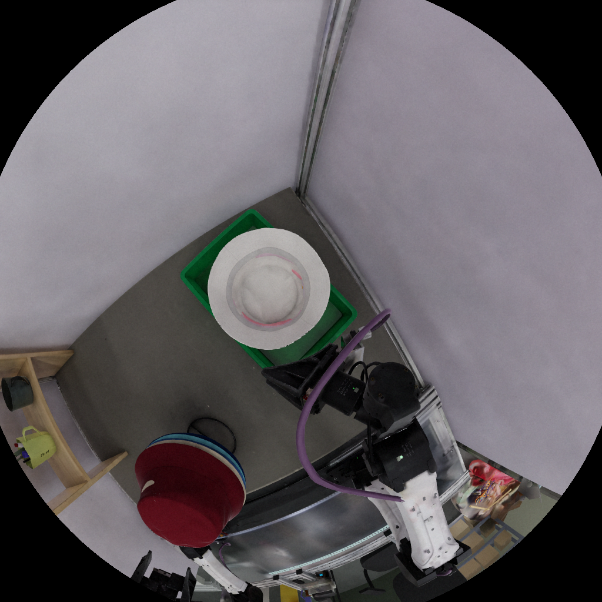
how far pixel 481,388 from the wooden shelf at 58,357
around 48 inches

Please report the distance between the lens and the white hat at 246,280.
around 21 inches

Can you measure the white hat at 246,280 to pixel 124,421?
around 24 inches

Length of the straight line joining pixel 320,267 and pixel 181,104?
around 15 inches

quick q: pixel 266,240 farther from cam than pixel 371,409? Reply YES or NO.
YES

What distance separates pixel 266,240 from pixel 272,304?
around 6 inches

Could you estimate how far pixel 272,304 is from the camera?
around 21 inches

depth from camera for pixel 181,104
around 8 inches

